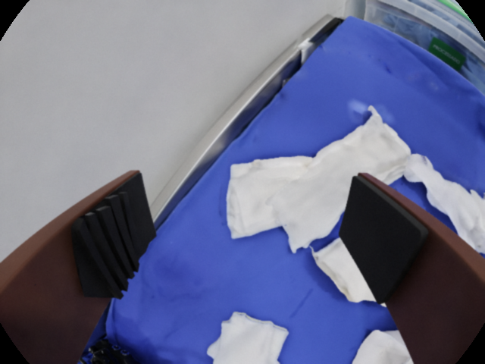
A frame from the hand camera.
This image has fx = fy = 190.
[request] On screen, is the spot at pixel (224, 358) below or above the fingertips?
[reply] Below.
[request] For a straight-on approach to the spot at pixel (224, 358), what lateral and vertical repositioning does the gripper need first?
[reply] 28 mm left; 272 mm down.
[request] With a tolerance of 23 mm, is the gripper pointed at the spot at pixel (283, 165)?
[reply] Nope.
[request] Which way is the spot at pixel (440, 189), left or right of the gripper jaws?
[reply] Right.
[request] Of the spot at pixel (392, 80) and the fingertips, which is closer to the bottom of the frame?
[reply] The fingertips.
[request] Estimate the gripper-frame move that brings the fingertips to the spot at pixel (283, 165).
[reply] 42 mm right; 33 mm down; 159 mm forward.
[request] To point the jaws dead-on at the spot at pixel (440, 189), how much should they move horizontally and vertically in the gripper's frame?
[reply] 276 mm right; 41 mm down.
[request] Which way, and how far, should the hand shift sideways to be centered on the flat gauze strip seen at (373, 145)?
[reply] 184 mm right.
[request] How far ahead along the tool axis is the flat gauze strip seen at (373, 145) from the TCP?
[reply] 181 mm.
